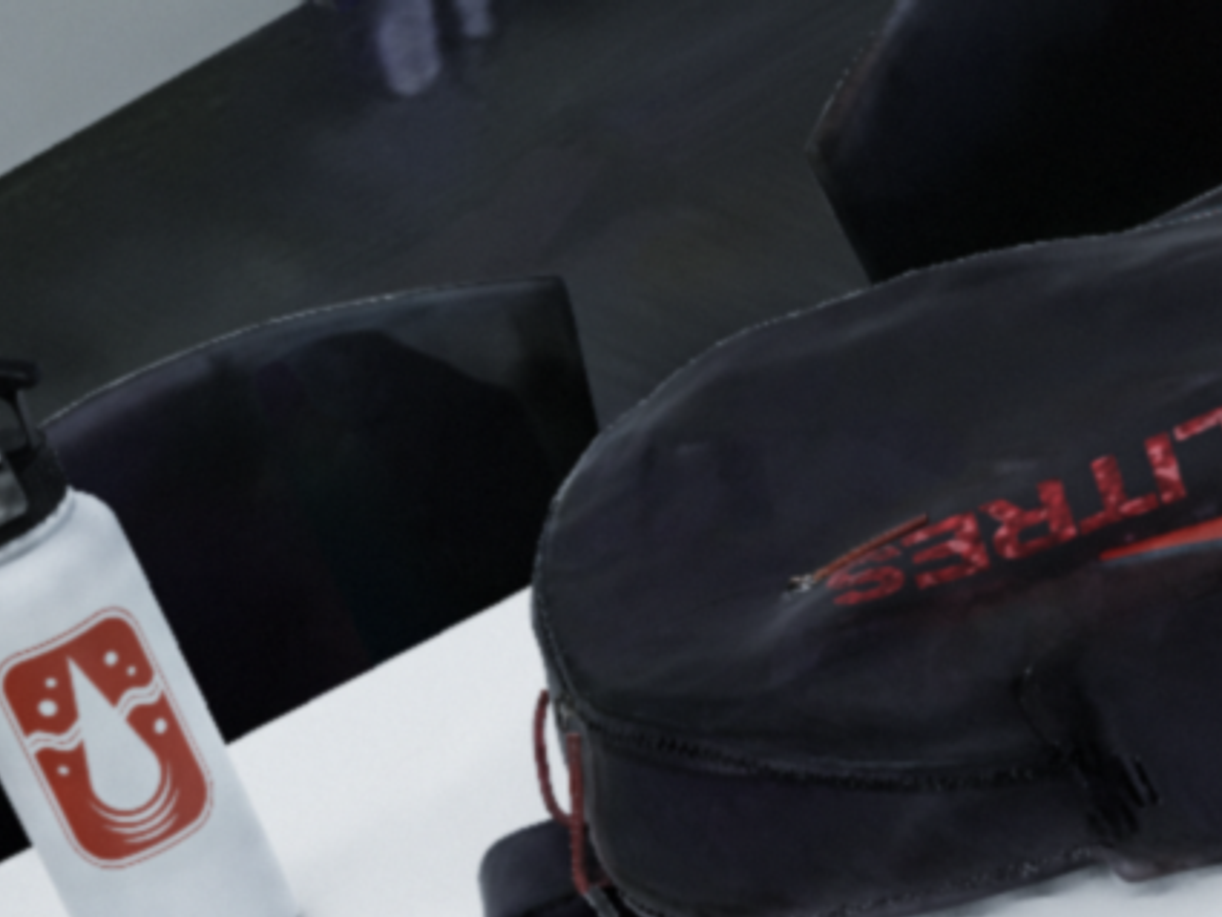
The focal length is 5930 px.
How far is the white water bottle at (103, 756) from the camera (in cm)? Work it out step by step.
True span ≈ 9.0 cm
Opposite edges: (11, 801), (206, 708)
Span in the image = √((206 − 11)² + (801 − 708)²) = 216 px
Depth = focal length × true span ÷ span in the image = 5930 × 9.0 ÷ 216 = 247.1 cm
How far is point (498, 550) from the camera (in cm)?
293.8
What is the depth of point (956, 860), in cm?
229.2
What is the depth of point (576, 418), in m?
2.904
